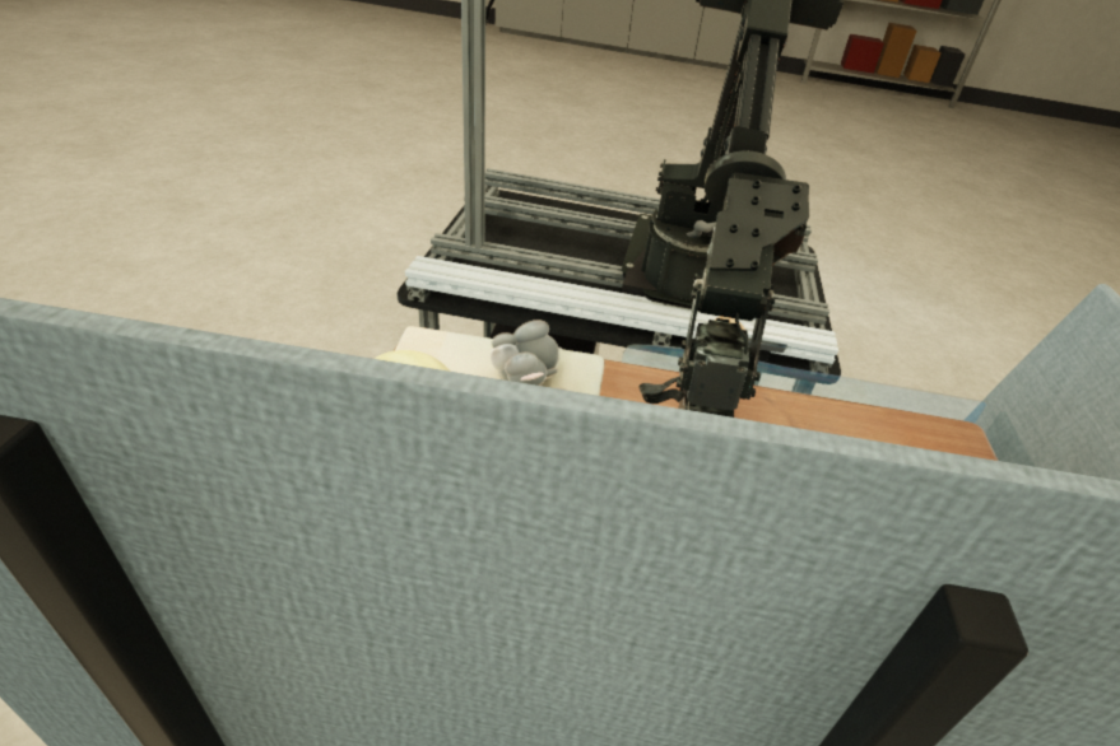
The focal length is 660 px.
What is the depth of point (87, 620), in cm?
24.5
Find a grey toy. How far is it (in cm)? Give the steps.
Location: (530, 363)
Edges: (497, 369), (556, 344)
Size in pixels = √((556 − 497)² + (369 − 344)²) = 64 px
Real size ≈ 4.3 cm
Distance = focal length × real size ÷ size in pixels = 660 × 4.3 ÷ 64 = 44.3 cm
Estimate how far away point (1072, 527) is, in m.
0.18
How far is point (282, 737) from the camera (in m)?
0.35
